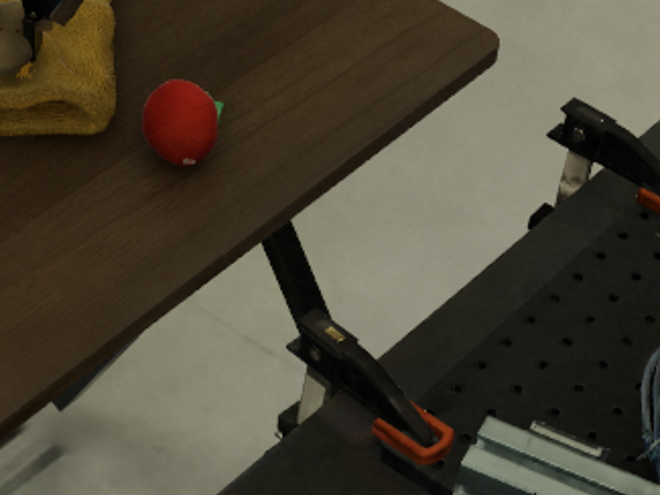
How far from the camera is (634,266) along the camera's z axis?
1.304 meters

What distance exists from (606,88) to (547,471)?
1608 mm

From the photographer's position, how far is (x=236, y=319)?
234.3 centimetres

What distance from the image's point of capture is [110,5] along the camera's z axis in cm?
156.1

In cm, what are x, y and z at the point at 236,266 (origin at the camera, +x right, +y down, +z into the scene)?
(-10.2, 2.1, 240.2)

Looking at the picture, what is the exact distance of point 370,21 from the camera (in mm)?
1576

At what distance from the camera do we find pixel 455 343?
1257 mm

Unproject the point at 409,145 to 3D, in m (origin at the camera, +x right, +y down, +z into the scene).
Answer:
(0.093, -0.121, 2.582)

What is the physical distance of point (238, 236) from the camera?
1.401 meters

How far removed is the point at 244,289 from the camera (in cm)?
237.8

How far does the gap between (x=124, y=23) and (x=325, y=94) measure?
156mm

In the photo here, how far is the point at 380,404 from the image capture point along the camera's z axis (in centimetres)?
118.1
